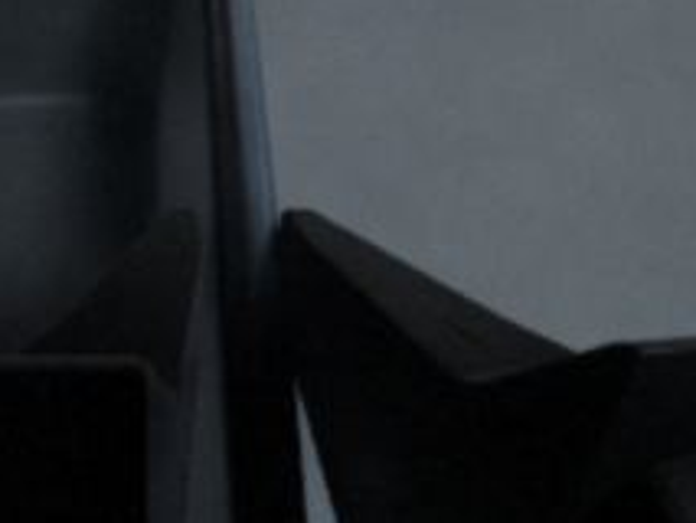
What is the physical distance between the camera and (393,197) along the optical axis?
10.86 inches

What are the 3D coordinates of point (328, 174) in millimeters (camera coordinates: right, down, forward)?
(-7, -30, 271)

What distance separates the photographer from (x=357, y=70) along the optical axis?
22.7cm

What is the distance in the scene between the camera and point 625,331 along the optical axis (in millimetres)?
324

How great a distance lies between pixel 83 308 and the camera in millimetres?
70

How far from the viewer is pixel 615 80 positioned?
0.696ft

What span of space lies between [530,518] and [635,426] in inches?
0.46

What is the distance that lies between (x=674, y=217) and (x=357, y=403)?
209 mm

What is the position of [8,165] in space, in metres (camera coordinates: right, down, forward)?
(-0.090, -0.026, 0.196)

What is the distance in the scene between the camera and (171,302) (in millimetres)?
74

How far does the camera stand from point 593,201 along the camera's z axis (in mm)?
258

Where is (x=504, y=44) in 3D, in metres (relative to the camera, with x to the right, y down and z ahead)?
(0.044, -0.059, 0.209)

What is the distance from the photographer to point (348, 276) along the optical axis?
3.34 inches

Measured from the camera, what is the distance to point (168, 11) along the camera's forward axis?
0.574ft
